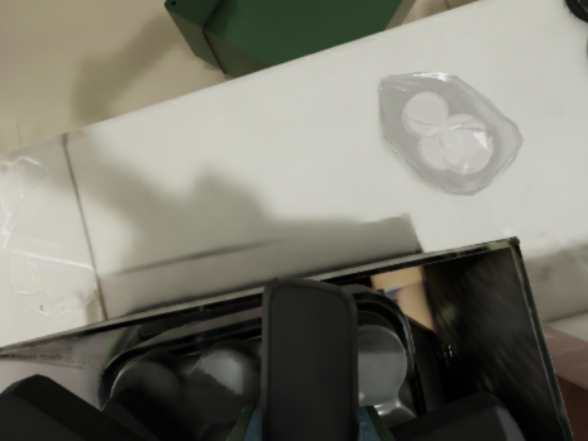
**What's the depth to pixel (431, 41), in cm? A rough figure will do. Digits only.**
29

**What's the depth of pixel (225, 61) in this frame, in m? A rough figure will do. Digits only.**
0.90

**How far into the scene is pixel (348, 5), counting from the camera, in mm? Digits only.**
772

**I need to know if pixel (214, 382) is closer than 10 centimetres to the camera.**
No.

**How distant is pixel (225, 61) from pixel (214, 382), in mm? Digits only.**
912

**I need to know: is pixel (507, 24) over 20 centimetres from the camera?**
Yes.

